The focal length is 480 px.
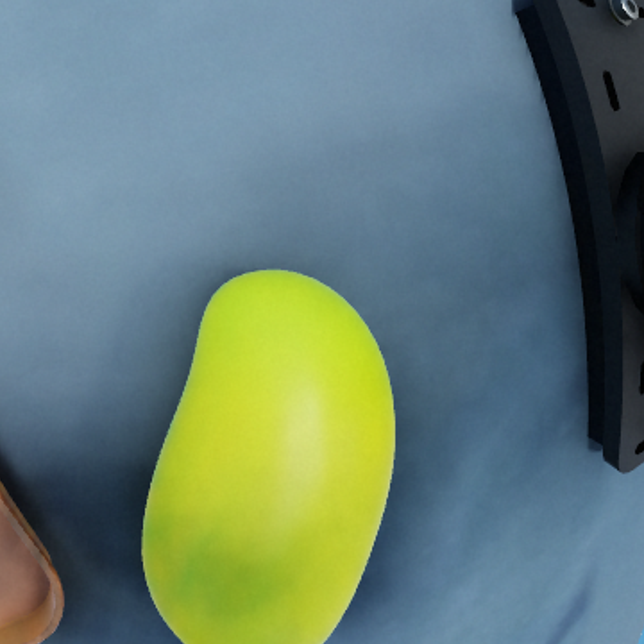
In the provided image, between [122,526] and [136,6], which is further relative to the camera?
[122,526]

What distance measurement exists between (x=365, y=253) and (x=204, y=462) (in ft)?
0.264

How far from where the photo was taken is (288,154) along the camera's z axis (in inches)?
5.26

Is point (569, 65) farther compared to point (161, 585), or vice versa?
point (569, 65)

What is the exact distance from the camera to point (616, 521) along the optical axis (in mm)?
222

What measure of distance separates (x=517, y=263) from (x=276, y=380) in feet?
0.365

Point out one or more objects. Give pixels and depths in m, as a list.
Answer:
- yellow mango [276,383]: 0.095 m

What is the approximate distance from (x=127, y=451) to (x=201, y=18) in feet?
0.431

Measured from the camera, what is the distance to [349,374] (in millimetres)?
99

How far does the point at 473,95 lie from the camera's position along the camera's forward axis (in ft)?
0.487

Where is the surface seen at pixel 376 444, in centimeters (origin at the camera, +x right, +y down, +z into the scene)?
(1.2, 2.6, 10.1)

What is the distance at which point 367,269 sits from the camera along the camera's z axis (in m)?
0.147

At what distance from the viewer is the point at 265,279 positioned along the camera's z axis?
4.16 inches

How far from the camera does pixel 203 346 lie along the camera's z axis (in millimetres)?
106

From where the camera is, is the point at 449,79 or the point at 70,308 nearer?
the point at 70,308

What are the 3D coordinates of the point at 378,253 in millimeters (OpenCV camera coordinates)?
(17, -22, 147)

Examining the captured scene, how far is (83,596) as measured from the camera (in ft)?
0.435

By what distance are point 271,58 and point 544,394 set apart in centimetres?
15.5
